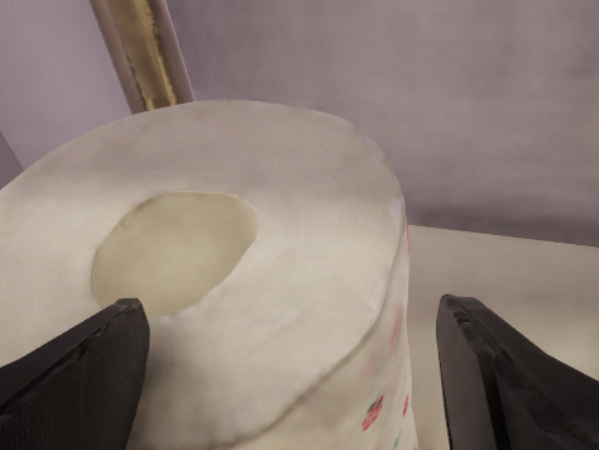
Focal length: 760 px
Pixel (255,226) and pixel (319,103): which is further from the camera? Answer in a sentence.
Pixel (319,103) is farther.
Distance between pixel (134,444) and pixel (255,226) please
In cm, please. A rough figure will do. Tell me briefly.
Estimated: 6cm.
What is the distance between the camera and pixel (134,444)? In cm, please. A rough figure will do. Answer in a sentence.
It's roughly 14cm from the lens.
